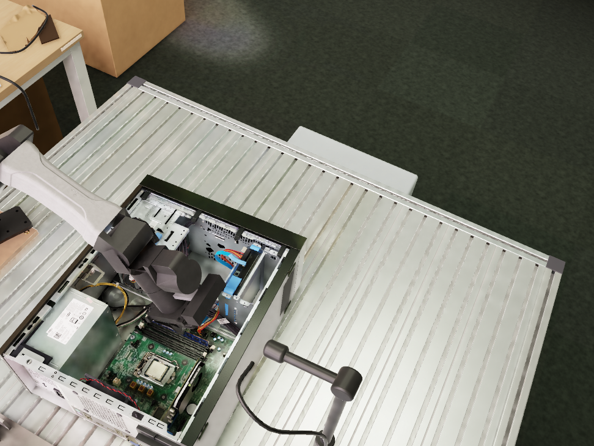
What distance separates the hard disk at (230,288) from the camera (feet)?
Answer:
Roughly 3.4 ft.
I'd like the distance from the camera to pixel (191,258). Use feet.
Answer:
Roughly 4.1 ft.
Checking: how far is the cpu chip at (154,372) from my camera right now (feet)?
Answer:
Roughly 3.5 ft.
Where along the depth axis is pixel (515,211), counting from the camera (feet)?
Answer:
Roughly 8.2 ft.
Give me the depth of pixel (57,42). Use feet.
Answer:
Roughly 5.8 ft.
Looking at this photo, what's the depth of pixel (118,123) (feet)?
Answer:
Roughly 4.9 ft.
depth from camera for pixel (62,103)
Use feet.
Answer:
Roughly 8.8 ft.
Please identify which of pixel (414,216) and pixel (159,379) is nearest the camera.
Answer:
Pixel (159,379).
